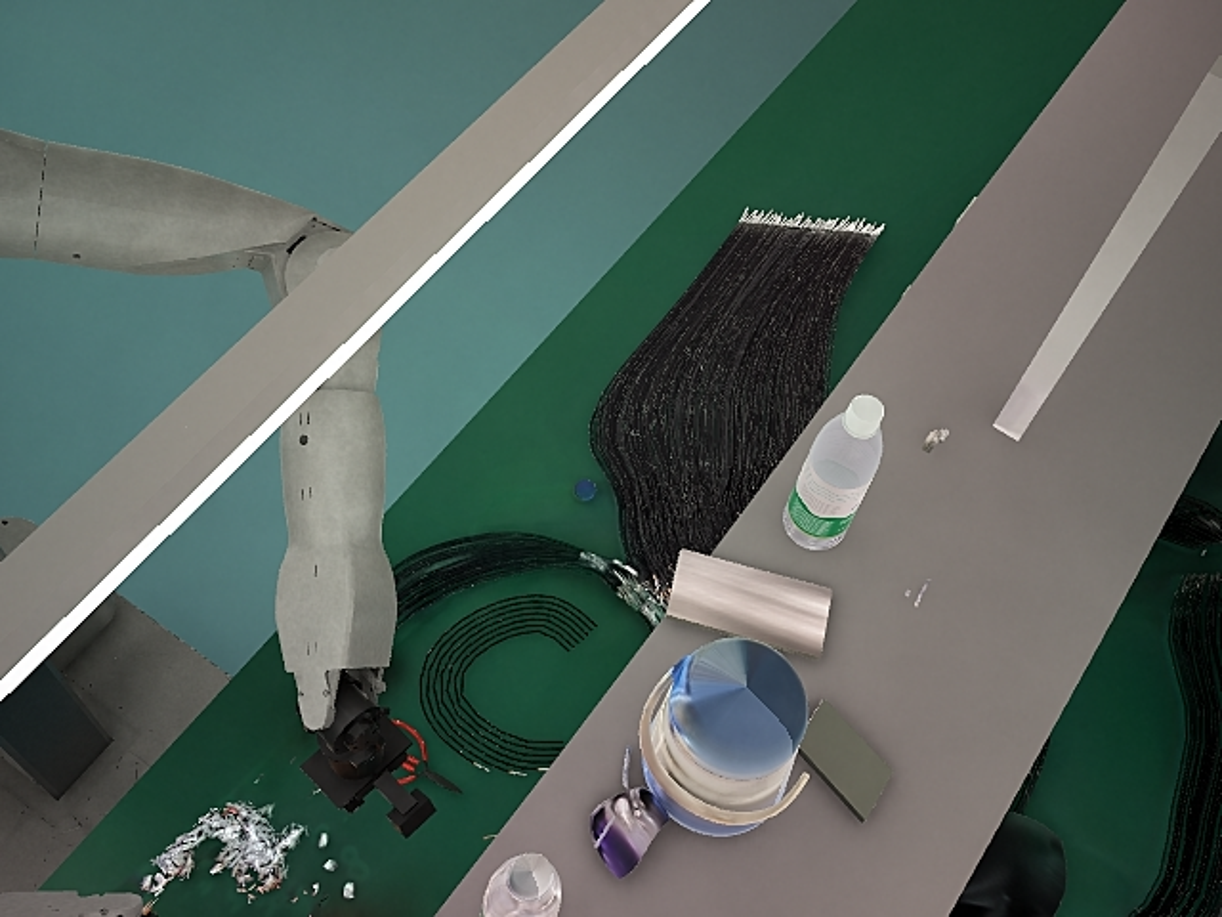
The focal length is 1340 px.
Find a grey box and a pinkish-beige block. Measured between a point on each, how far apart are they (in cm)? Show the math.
Grey box: at (842, 772), depth ≈ 121.9 cm
Pinkish-beige block: at (713, 587), depth ≈ 130.4 cm
Difference across the image ≈ 19.5 cm
Depth difference = 130.4 - 121.9 = 8.5 cm
Distance = √(difference across the image² + depth difference²) = √(19.5² + 8.5²) = 21.3 cm
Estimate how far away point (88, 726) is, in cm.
206.7
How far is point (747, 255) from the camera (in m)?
2.099
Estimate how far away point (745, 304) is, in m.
2.059
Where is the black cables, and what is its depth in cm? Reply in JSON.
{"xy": [1196, 805], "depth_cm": 171.7}
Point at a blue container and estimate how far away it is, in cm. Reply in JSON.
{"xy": [745, 803], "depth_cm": 111.8}
